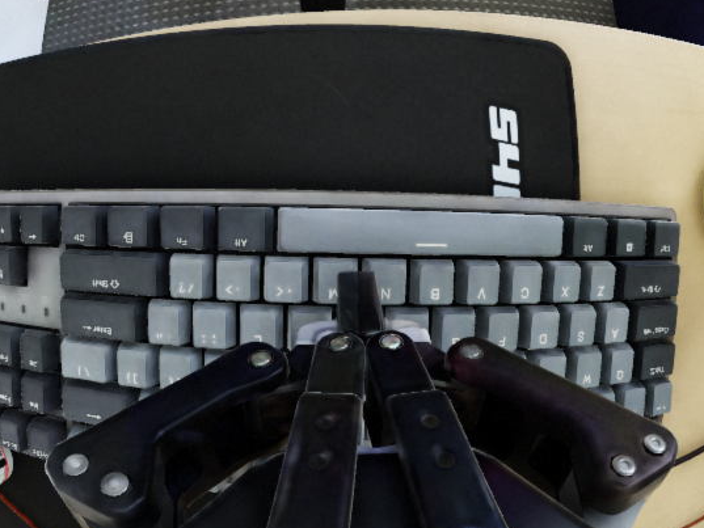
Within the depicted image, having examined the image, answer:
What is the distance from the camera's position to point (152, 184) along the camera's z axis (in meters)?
0.18

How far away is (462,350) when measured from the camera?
0.330 feet

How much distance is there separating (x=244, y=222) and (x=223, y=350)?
0.171 ft

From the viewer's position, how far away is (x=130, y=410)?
7.9 cm

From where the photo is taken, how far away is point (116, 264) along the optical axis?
15.9 centimetres

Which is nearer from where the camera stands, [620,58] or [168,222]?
[168,222]

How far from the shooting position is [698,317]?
0.21m

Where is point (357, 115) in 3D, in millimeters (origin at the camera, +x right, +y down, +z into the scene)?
(3, -65, 186)

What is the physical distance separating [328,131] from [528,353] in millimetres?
129

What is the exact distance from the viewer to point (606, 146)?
0.646 feet

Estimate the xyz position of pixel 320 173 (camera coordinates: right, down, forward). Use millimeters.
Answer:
(-14, -39, 188)

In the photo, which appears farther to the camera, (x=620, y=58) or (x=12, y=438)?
(x=620, y=58)

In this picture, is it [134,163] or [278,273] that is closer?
[278,273]

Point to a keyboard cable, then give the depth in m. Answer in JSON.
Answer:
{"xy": [692, 455], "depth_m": 0.210}

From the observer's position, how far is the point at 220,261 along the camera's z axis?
0.16 meters

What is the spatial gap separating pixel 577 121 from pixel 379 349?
0.551 ft

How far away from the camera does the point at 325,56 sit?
0.18 m

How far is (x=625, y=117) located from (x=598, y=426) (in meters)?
0.19
